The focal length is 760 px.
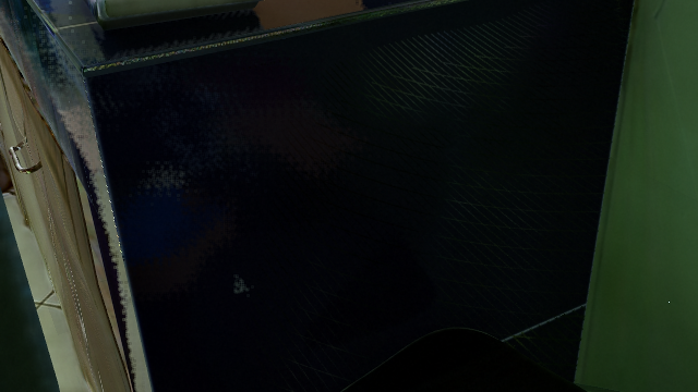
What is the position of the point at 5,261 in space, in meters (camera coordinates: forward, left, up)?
(0.168, 0.076, -0.015)

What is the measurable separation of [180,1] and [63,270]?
73.6 centimetres

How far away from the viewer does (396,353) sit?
2.473 feet

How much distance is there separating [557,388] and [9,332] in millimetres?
609

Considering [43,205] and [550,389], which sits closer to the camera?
[550,389]

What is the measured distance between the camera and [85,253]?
2.341ft

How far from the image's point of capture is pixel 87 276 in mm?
745

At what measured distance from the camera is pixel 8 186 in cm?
209.7

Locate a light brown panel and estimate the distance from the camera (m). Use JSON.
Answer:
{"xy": [110, 375], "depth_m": 0.974}

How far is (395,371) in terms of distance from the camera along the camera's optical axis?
2.369 ft

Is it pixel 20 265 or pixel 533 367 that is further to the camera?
pixel 533 367

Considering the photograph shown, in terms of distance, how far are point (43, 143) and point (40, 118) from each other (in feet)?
0.139

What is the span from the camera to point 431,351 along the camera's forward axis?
746 mm

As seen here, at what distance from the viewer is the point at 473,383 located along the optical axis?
70.5 cm

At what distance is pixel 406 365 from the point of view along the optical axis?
0.729 metres

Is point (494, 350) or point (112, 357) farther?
point (112, 357)

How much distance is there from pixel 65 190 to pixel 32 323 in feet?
1.850

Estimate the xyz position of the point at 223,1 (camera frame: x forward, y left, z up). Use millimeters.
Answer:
(537, 89, 137)
